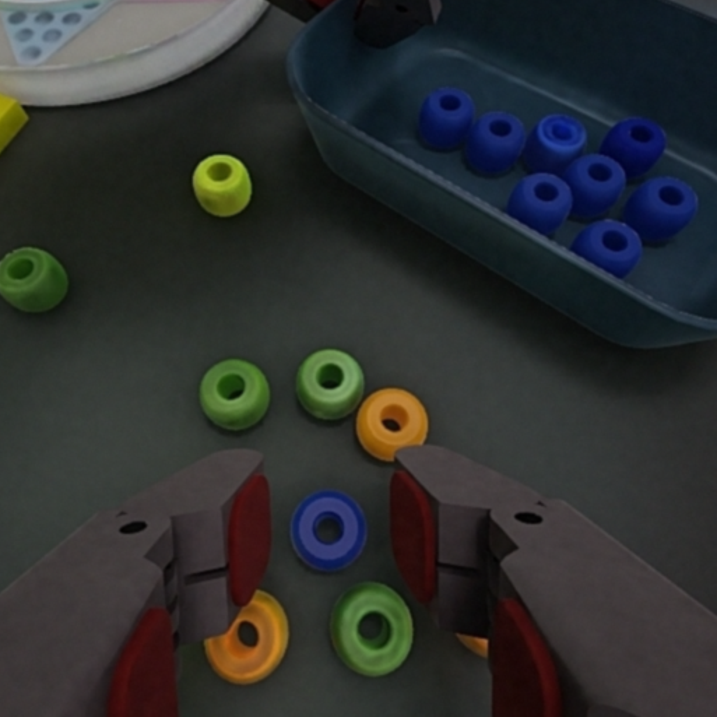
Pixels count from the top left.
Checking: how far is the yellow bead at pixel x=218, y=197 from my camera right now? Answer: 9 inches
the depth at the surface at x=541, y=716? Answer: 3 inches
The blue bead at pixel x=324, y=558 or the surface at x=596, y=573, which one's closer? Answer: The surface at x=596, y=573
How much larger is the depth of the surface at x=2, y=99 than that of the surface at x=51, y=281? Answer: 2 inches
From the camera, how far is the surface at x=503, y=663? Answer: 3 inches
